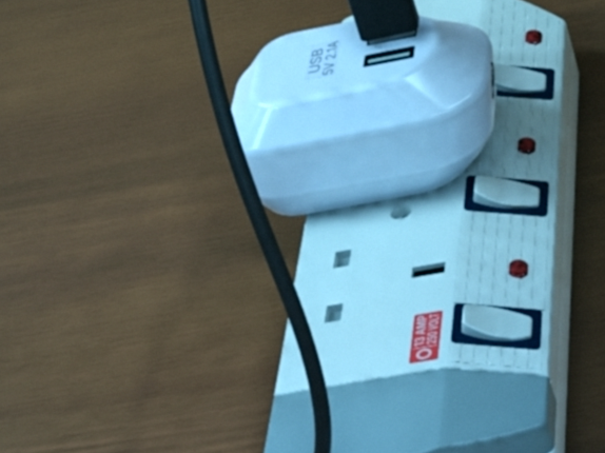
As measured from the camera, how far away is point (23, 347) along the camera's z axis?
71.2 cm

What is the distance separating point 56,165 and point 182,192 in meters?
0.05

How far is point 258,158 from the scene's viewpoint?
0.66m

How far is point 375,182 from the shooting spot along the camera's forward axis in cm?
66.2

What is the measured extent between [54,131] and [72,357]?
122 millimetres

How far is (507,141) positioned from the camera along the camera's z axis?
0.68 m

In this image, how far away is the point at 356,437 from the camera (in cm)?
59.4

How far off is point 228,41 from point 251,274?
0.427 ft

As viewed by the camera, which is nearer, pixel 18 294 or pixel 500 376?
pixel 500 376

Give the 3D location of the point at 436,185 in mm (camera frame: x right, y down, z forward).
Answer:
(34, -10, 664)

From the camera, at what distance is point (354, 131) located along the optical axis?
0.66 metres

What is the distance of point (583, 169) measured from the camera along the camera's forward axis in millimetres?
703

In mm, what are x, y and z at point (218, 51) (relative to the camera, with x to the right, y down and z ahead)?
(-26, -54, 814)

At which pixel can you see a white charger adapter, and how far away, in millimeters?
[371,109], 654 millimeters

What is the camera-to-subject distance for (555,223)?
2.143 feet

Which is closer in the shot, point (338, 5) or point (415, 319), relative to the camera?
point (415, 319)

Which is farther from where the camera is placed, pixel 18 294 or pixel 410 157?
pixel 18 294

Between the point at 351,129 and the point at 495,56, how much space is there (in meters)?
0.07
